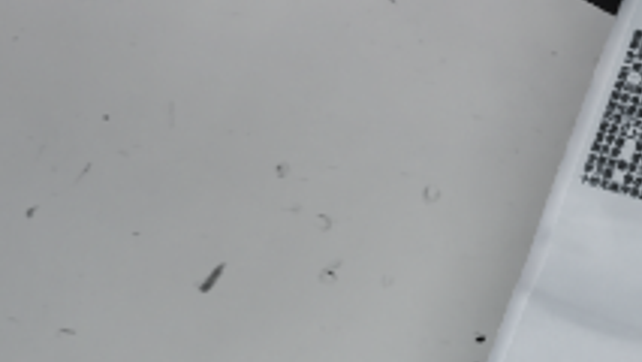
**Question:** The spot at pixel (586, 67) and the white remote control at (631, 297): which of them is farther from the lens? Format: JSON
**Answer:** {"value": "spot at pixel (586, 67)"}

**Question:** Give me the depth of the spot at pixel (568, 85). Measure in cm. No need to be exact. Format: JSON
**Answer:** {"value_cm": 46}

**Question:** Camera-to-spot at pixel (324, 46) range (cm)? No need to be exact. Format: JSON
**Answer:** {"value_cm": 48}

**Question:** Report the point-to-point distance between the white remote control at (631, 297) and the spot at pixel (613, 131). Measure in cm. No need to be exact. Format: JSON
**Answer:** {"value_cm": 3}

**Question:** Determine whether the spot at pixel (613, 131) is positioned at a distance of less than 20 centimetres from the camera. Format: JSON
**Answer:** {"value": false}

